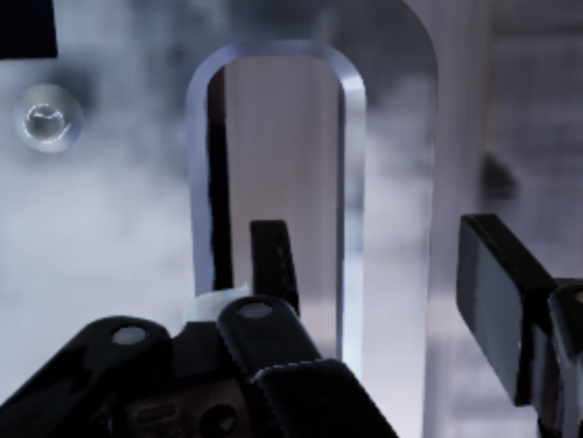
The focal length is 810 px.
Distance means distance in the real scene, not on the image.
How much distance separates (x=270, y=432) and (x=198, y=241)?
78 mm

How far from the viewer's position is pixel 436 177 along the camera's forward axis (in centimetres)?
96.8

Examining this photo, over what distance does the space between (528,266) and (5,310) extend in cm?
10.5

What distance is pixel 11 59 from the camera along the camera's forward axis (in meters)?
0.150

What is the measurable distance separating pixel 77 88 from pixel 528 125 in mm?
864

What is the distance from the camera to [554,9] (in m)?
0.907

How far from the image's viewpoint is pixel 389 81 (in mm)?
157

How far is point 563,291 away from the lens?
0.415 ft

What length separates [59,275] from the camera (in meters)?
0.167

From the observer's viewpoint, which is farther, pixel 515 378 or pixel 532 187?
pixel 532 187

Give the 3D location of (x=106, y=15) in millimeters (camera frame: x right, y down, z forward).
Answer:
(-35, -38, 149)

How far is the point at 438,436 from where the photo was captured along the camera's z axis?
109.6 cm

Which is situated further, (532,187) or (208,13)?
(532,187)

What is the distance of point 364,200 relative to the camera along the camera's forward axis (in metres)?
0.165

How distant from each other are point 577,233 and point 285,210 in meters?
0.357

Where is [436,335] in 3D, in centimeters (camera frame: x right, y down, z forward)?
(18.2, 14.6, 104.3)

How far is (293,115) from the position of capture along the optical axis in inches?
36.60

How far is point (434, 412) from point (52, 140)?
1.000m

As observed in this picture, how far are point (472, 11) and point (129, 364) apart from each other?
862 millimetres

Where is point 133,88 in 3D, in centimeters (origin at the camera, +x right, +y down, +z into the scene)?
(-3.1, -2.5, 15.4)
